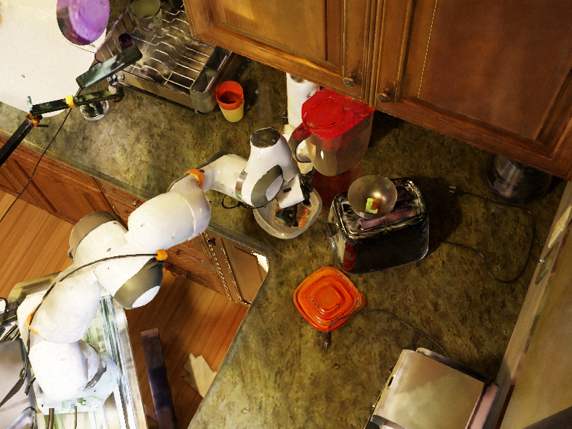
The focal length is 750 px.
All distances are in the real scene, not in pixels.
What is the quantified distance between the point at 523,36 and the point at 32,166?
177.1cm

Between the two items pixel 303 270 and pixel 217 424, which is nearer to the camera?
pixel 217 424

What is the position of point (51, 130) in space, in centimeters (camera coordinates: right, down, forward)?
(-69.8, -25.0, 224.6)

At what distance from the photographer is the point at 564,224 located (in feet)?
5.818

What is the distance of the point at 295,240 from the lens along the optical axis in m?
2.064

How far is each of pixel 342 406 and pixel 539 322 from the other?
540 mm

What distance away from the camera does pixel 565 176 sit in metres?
1.521

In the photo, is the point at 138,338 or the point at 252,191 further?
the point at 138,338

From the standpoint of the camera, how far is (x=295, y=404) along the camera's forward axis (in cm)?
188.7

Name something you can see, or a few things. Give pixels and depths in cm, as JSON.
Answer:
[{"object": "pitcher", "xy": [332, 159], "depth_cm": 201.2}]

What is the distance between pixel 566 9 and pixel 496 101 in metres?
0.292

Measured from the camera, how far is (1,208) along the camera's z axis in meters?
3.177

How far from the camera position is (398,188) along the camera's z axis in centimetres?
190.8

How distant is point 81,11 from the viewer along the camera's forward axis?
215.0cm

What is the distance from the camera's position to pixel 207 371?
9.346 feet

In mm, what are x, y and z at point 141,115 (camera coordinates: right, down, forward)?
(-433, -295, 2251)

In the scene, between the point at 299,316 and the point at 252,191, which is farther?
the point at 299,316

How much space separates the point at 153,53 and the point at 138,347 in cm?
118.1
